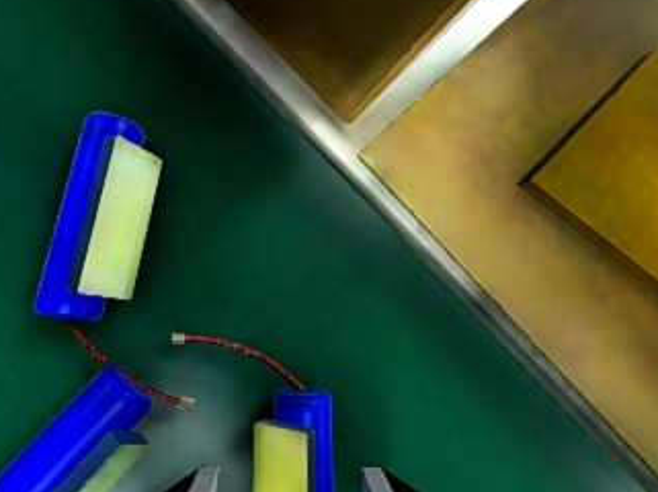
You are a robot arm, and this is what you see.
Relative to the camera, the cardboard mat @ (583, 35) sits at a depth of 0.21 m.
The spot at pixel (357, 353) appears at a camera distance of 0.16 m.
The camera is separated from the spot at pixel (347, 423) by 0.15 m.
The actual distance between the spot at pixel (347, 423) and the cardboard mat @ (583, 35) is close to 0.21 m.
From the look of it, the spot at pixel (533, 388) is 0.18 m from the camera.
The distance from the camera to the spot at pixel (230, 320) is 0.14 m.
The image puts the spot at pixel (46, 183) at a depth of 0.13 m.
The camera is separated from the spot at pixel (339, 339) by 0.16 m.
